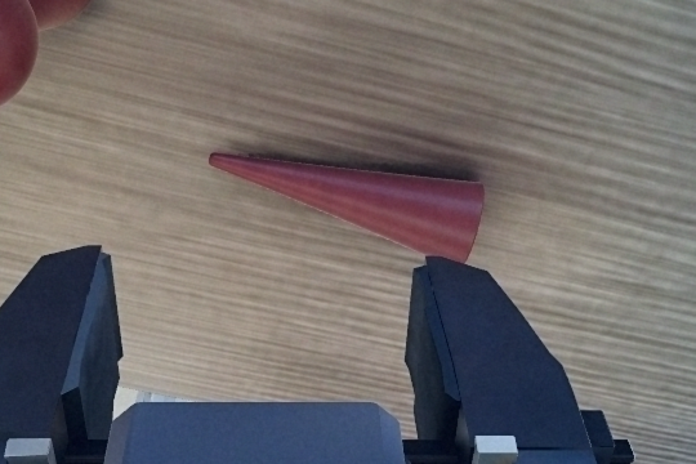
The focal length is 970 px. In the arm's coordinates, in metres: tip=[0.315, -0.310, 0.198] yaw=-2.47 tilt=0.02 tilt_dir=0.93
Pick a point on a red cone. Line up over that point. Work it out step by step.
Red cone: at (441, 228)
Spot straight below the gripper: (279, 44)
Offset right in the picture ≈ 0.043 m
Offset up in the picture ≈ -0.043 m
Picture right, in the arm's axes = (cos(yaw), sin(yaw)) = (cos(-2.47), sin(-2.47)) = (-0.783, -0.622)
Picture up, in the arm's axes = (-sin(yaw), cos(yaw)) = (0.622, -0.783)
Move = offset right × picture right + offset up × picture up = 0.043 × (-0.783, -0.622) + (-0.043) × (0.622, -0.783) = (-0.060, 0.007) m
New position = tip + move = (0.315, -0.310) + (-0.060, 0.007) = (0.255, -0.303) m
Length of the move = √((-0.060)² + 0.007²) = 0.060 m
Lined up to begin with (within 0.02 m)? 0.060 ≥ 0.02, so no
